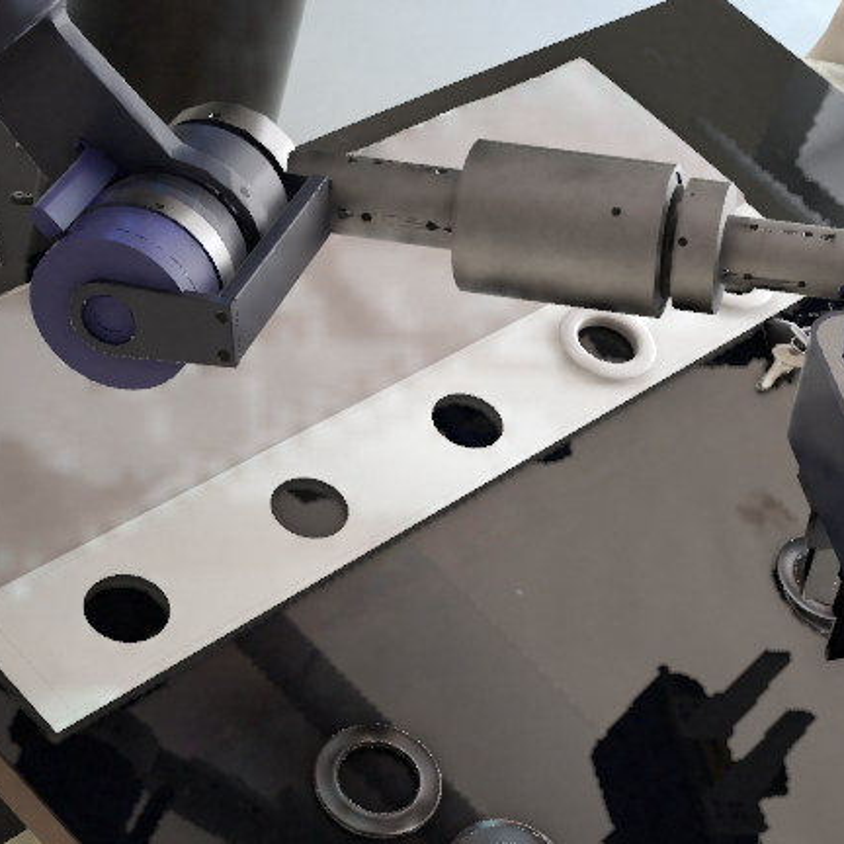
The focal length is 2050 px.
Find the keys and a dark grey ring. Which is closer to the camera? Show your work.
Keys: at (780, 342), depth ≈ 138.4 cm
Dark grey ring: at (331, 801), depth ≈ 103.9 cm
Comparison: 103.9 < 138.4
Closer: dark grey ring
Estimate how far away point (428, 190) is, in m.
0.944
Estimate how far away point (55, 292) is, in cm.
86.5
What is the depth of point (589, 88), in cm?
150.4
